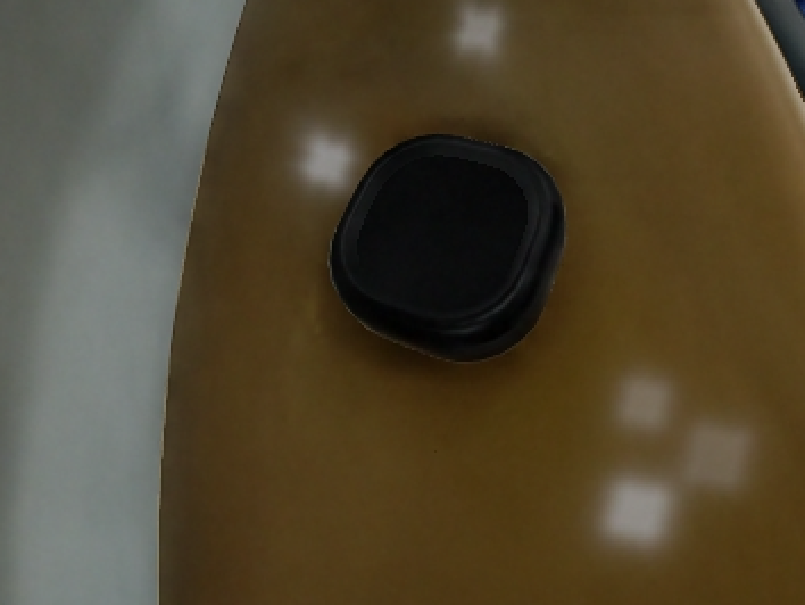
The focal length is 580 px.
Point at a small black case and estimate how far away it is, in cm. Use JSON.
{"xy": [440, 221], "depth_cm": 13.9}
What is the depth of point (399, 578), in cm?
12.2
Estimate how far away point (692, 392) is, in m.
0.13
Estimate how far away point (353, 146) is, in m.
0.18
